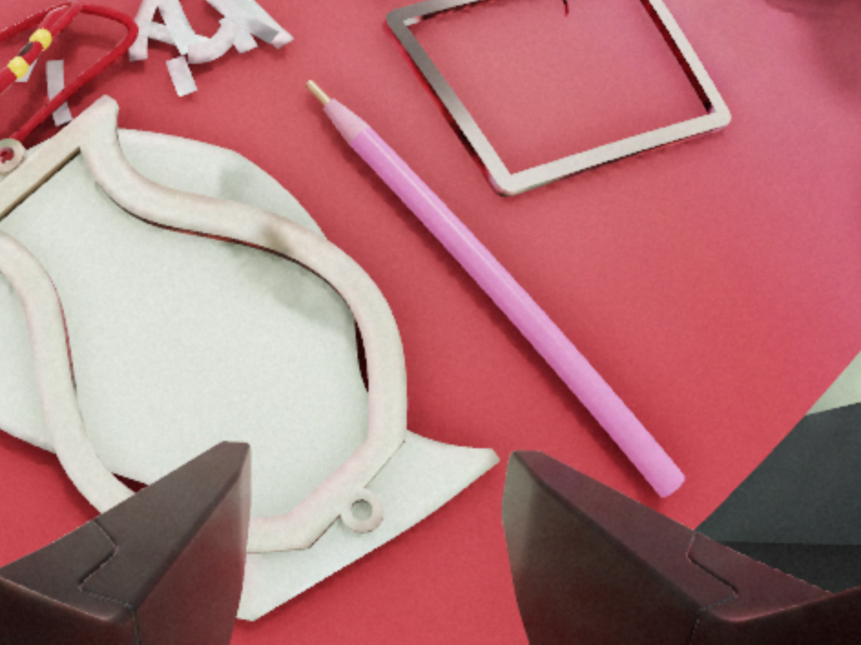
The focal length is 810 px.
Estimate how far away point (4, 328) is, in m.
0.18
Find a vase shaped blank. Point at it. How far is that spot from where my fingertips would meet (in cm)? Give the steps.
Where the fingertips would meet: at (379, 484), depth ≈ 11.1 cm
Vase shaped blank: at (163, 381), depth ≈ 17.8 cm
Forward = object depth − fingertip depth = 17.8 − 11.1 = 6.7 cm
Right of the fingertips ≈ -4.4 cm
Down from the fingertips ≈ -1.1 cm
Straight-line distance = √(forward² + right² + down²) = √(6.7² + (-4.4)² + (-1.1)²) = 8.1 cm
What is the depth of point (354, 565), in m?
0.18
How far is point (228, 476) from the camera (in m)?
0.09
